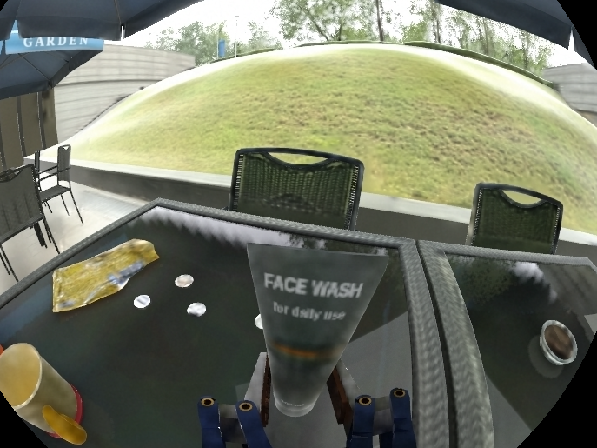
Report fingertip-to-yellow snack packet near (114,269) range.
1) 0.42 m 2) 0.89 m

1) 0.42 m

